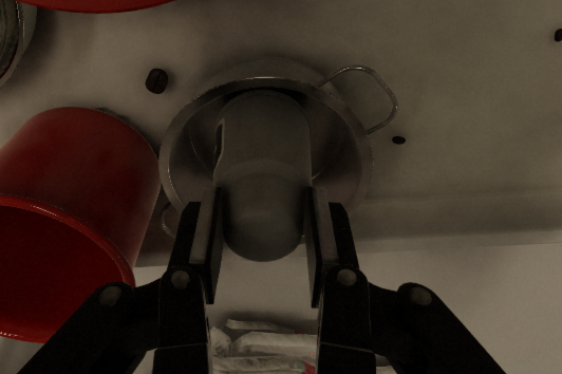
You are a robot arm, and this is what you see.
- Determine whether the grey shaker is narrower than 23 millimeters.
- No
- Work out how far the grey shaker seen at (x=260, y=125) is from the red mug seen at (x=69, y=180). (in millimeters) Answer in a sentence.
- The vector from the grey shaker seen at (x=260, y=125) to the red mug seen at (x=69, y=180) has a length of 81 millimeters.
